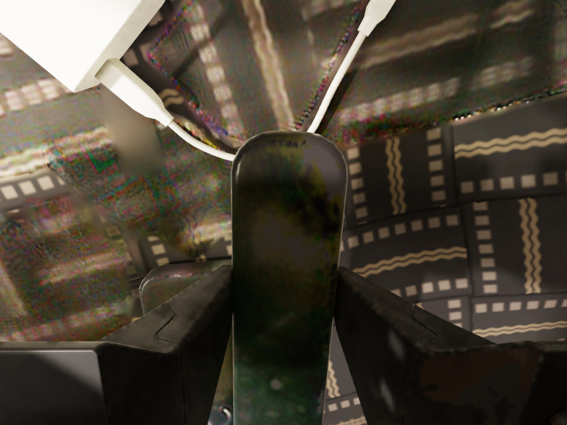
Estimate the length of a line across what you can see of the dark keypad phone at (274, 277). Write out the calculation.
Actual span ≈ 3.2 cm
Endpoints: (233, 277), (337, 277)
Span in the image = 337 - 233 = 104 px
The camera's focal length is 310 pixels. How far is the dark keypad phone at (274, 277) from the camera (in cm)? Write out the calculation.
Distance = focal length * actual span / span in the image = 310 * 3.2 / 104 = 9.5 cm
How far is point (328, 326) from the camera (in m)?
0.101
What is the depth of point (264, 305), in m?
0.098
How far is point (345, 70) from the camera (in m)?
0.128
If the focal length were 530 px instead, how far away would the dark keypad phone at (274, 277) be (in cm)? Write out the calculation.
Distance = focal length * actual span / span in the image = 530 * 3.2 / 104 = 16.3 cm
